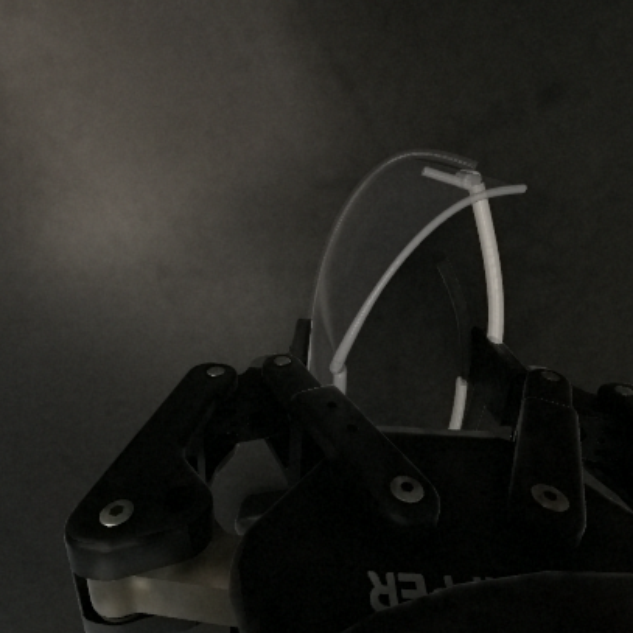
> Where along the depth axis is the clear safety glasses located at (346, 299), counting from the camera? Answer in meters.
0.118 meters
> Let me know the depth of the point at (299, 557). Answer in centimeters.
6.6 centimeters
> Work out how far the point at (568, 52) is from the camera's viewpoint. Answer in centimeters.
14.4 centimeters
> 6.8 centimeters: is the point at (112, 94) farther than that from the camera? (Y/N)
Y
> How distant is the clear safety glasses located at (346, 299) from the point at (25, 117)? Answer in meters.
0.155 meters
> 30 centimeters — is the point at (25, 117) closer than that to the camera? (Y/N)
Y
